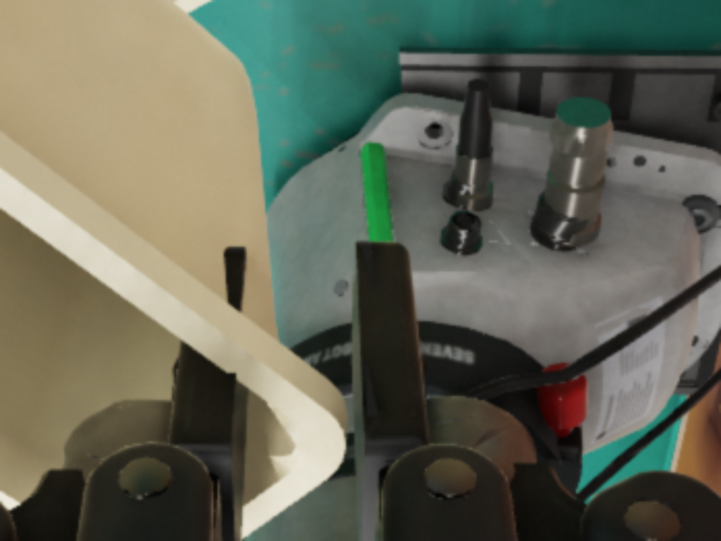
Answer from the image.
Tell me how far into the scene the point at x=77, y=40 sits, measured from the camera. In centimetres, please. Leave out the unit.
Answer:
16.6
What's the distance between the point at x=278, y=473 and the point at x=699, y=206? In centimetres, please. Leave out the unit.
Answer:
45.8
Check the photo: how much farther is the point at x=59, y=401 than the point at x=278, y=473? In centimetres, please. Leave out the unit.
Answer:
3.7
